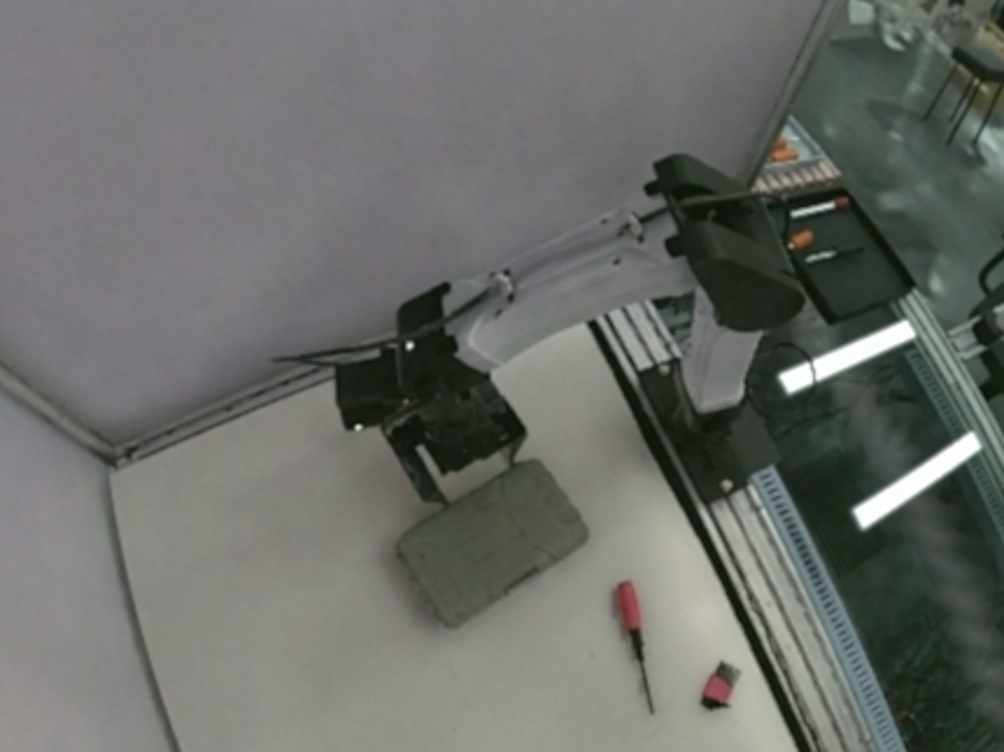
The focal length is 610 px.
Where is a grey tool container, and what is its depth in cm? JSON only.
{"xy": [518, 513], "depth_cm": 67.2}
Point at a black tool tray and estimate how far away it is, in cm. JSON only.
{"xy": [839, 278], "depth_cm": 90.1}
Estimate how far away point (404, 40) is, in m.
0.427
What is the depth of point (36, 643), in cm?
42.2
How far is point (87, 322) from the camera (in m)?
0.512
